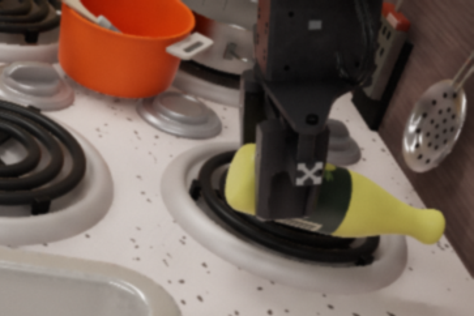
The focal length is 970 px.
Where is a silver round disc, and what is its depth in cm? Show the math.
Location: (193, 115)
Edge pixels: (136, 104), (221, 125)
Apparent size = √((221 − 136)² + (125 − 104)²) = 88 px
Actual size ≈ 5.5 cm
Depth = focal length × actual size / apparent size = 970 × 5.5 / 88 = 60.6 cm
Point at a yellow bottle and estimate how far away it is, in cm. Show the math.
Location: (358, 212)
Edge pixels: (356, 237), (372, 180)
Apparent size = √((372 − 356)² + (237 − 180)²) = 59 px
Actual size ≈ 2.8 cm
Depth = focal length × actual size / apparent size = 970 × 2.8 / 59 = 46.0 cm
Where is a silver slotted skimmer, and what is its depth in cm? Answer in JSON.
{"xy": [439, 110], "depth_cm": 58.0}
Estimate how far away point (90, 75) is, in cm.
59.2
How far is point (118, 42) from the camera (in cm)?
57.3
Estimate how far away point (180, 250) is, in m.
0.478
